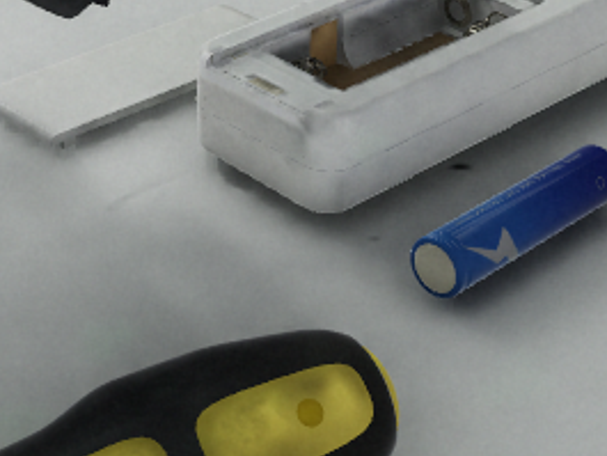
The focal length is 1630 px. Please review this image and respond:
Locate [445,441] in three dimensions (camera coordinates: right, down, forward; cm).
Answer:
(1.9, 2.9, 22.2)

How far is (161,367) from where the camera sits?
0.631ft

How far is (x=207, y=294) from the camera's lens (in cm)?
25.1

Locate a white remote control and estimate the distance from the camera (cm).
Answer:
(477, 14), 30.4 cm

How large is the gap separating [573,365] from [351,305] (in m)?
0.035

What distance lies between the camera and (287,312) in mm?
247

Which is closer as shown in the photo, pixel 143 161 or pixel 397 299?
pixel 397 299

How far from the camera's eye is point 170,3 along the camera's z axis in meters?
0.346

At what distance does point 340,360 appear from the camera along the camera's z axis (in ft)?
0.641

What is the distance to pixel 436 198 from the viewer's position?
27.7cm

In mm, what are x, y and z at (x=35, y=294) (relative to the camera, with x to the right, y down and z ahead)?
(-41, 10, 250)

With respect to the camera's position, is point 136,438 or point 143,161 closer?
point 136,438

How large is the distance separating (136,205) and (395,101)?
4.7 cm

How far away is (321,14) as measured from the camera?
0.290m

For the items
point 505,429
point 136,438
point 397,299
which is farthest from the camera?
point 397,299

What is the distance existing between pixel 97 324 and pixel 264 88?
0.168ft

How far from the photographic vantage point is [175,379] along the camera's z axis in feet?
0.621

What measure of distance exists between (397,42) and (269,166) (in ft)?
0.153
